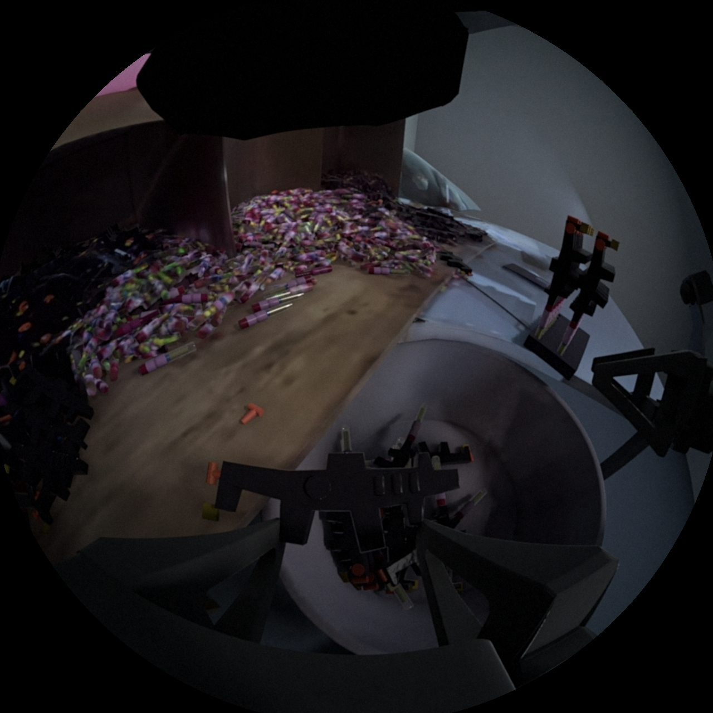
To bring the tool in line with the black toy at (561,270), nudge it right.
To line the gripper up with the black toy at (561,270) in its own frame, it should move 22.6 centimeters to the right and 17.3 centimeters up.
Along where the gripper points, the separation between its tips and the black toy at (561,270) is 10.6 centimeters.
